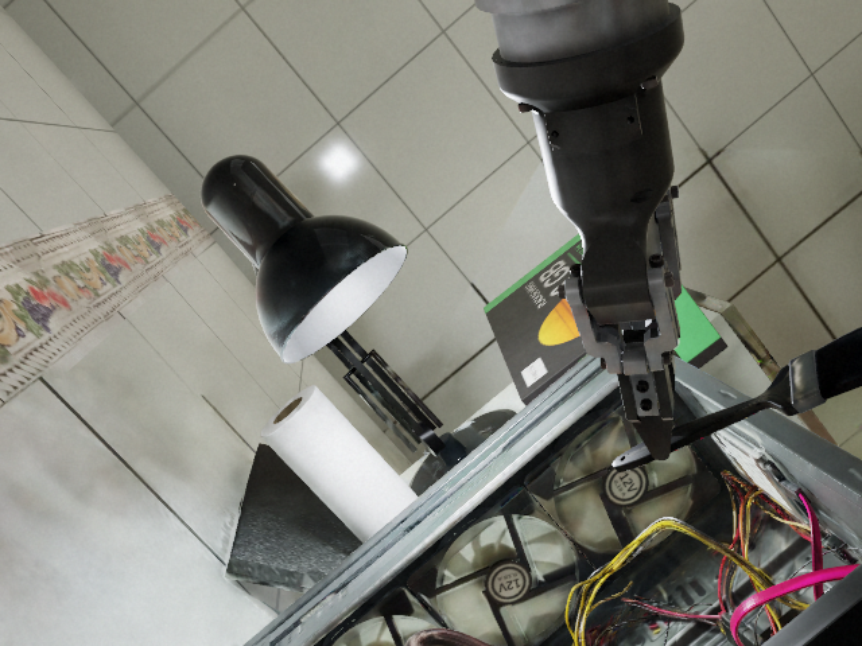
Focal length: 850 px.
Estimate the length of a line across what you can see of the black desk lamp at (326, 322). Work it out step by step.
True span ≈ 12.2 cm
Edge pixels: (281, 360), (408, 253)
Span in pixels = √((408 - 281)² + (360 - 253)²) = 166 px
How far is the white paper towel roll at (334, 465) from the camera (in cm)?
79.2
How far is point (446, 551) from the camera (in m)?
0.666
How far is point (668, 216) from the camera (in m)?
0.364
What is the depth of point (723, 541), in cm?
66.3
